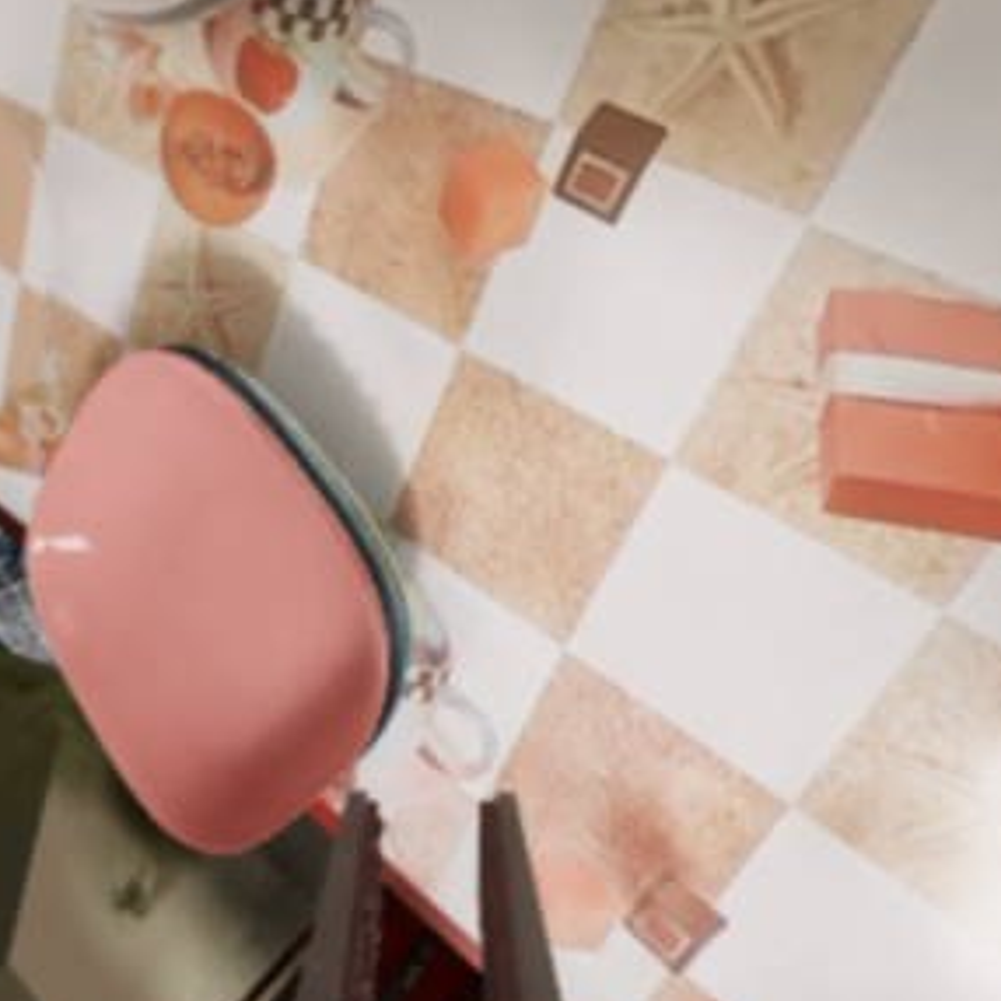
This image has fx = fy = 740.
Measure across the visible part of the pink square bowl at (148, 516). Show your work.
Actual size ~ 14.6 cm
Edges: (77, 418), (325, 790)
Size in the image = sqrt((325 - 77)**2 + (790 - 418)**2) = 447 px
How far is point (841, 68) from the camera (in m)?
0.159
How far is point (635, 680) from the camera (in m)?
0.205
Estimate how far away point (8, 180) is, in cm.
30.9
